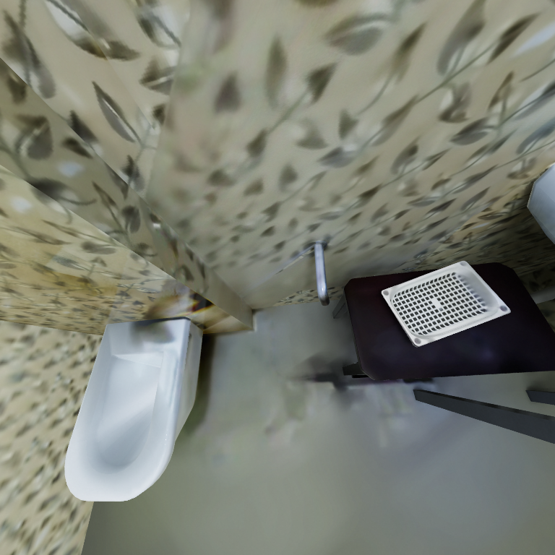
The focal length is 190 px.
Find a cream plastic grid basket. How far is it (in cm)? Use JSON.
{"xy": [440, 291], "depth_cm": 59.5}
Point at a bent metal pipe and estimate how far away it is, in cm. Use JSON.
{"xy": [321, 274], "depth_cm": 55.7}
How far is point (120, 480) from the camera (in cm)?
59.9
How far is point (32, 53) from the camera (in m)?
0.219
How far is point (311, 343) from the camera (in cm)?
106.6
